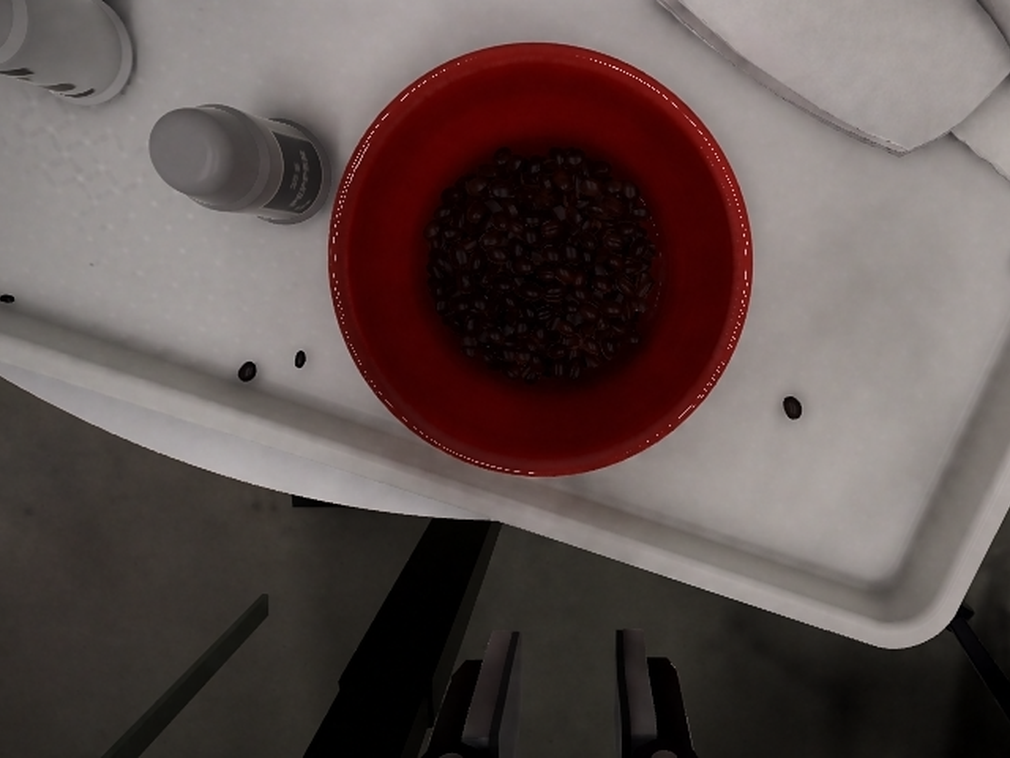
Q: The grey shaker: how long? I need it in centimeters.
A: 7.6
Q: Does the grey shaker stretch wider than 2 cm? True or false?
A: true
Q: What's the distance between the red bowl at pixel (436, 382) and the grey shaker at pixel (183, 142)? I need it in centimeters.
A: 12.3
